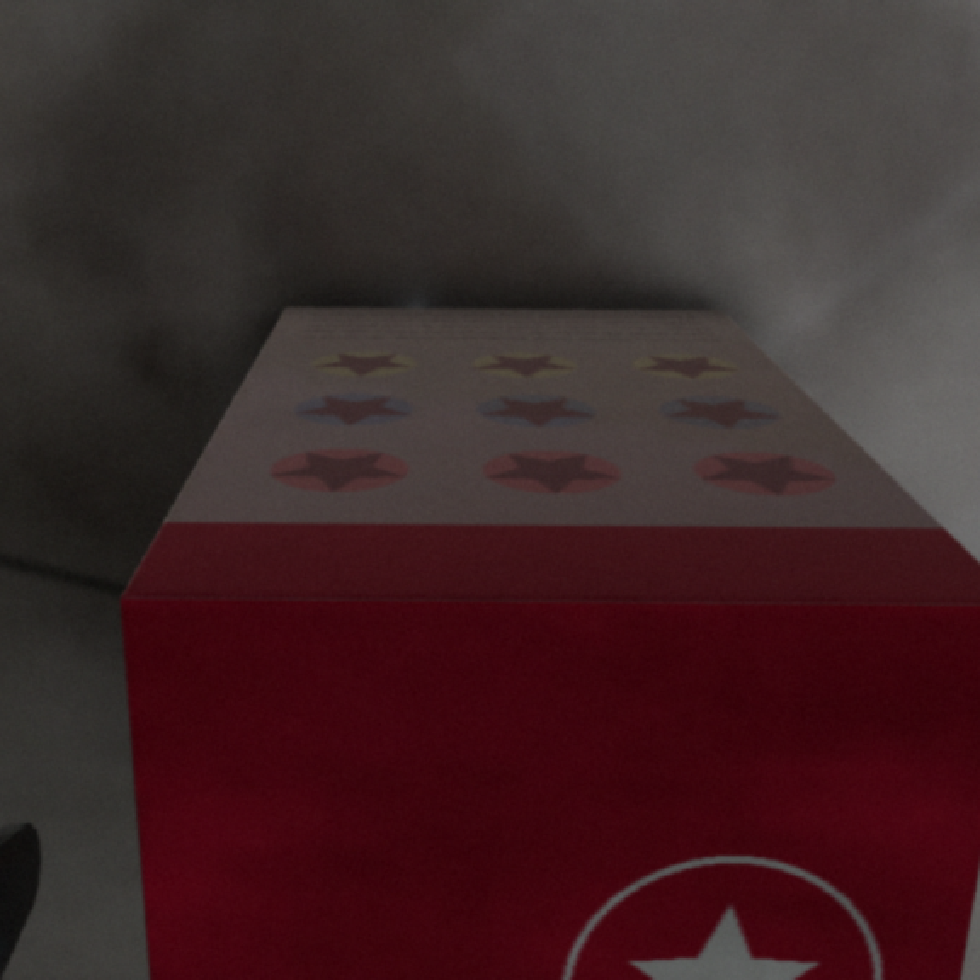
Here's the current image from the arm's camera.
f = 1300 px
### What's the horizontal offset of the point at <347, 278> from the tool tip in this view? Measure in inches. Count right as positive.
-0.9

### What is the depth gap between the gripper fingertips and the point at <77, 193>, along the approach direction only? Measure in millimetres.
70

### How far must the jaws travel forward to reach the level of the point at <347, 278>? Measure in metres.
0.072

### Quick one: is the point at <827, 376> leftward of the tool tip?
No.

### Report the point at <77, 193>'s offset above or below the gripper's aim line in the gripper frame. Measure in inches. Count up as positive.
2.7

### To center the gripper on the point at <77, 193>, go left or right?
left

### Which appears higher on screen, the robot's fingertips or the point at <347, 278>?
The point at <347, 278>.

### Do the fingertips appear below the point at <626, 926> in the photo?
No.

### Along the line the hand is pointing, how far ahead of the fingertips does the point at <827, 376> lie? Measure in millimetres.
75

